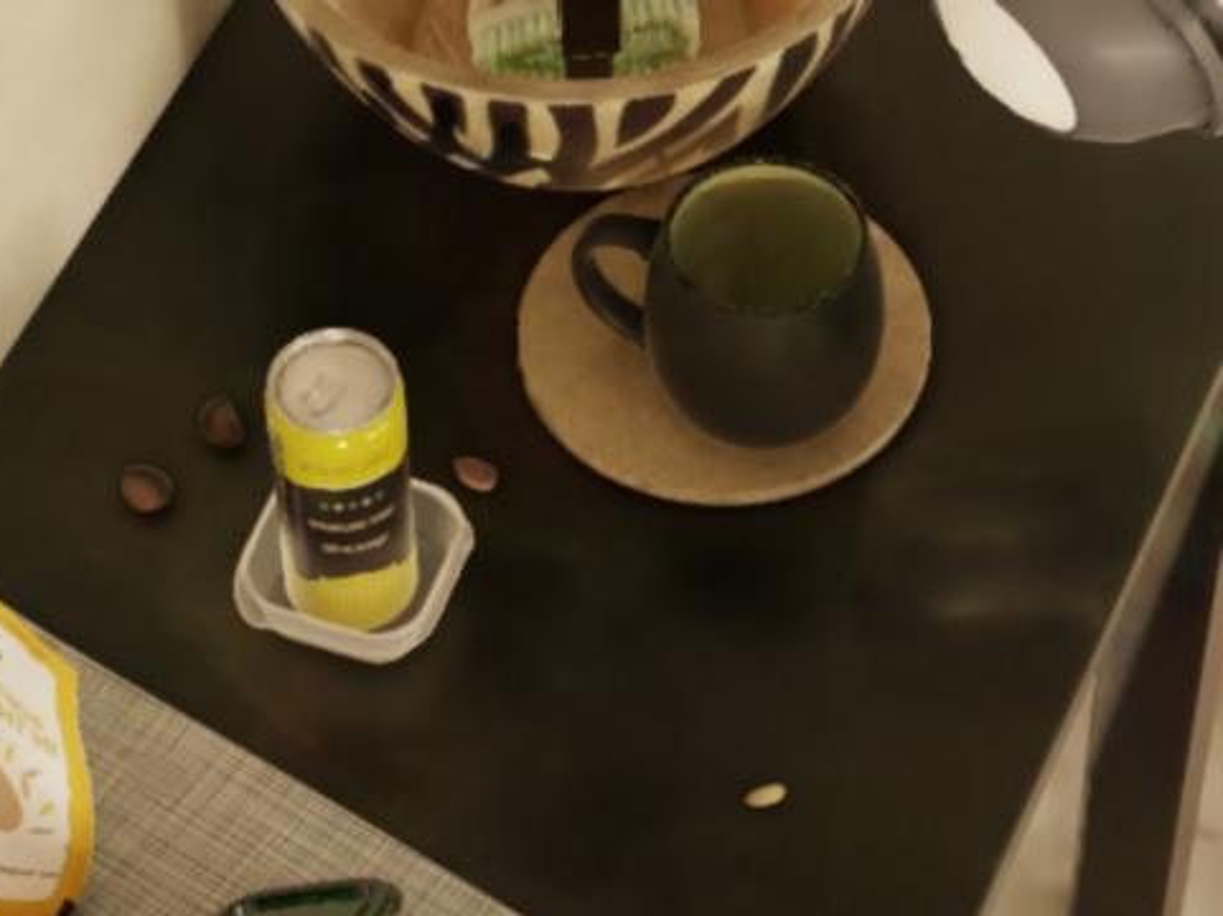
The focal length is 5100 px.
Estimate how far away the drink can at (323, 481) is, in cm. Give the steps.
Physical size ≈ 5.6 cm
Edges: (275, 486), (409, 473)
Size in pixels = √((409 − 275)² + (486 − 473)²) = 135 px
Depth = focal length × physical size ÷ size in pixels = 5100 × 5.6 ÷ 135 = 211.6 cm
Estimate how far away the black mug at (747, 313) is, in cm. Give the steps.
Physical size ≈ 12.3 cm
Edges: (691, 181), (803, 443)
Size in pixels = √((803 − 691)² + (443 − 181)²) = 285 px
Depth = focal length × physical size ÷ size in pixels = 5100 × 12.3 ÷ 285 = 220.1 cm
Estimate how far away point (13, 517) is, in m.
2.231
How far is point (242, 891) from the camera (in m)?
2.110
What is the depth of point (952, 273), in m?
2.286
